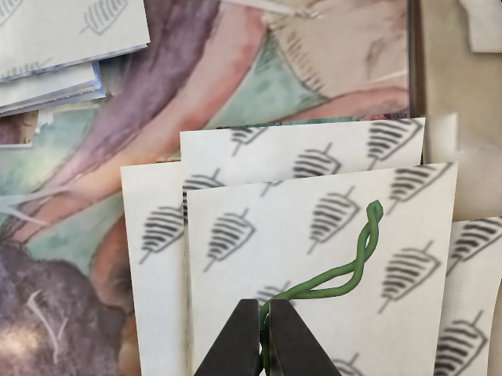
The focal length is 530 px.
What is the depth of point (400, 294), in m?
0.206
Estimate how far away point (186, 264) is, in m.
0.228
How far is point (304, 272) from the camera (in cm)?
21.4
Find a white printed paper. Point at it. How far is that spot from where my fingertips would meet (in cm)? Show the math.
Where the fingertips would meet: pixel (260, 316), depth ~ 12.1 cm
White printed paper: pixel (166, 338), depth ~ 22.3 cm
Ahead = object depth - fingertip depth = 22.3 - 12.1 = 10.2 cm
Right of the fingertips ~ -3.7 cm
Down from the fingertips ~ 3.3 cm
Total distance = sqrt(ahead**2 + right**2 + down**2) = sqrt(10.2**2 + (-3.7)**2 + 3.3**2) = 11.3 cm
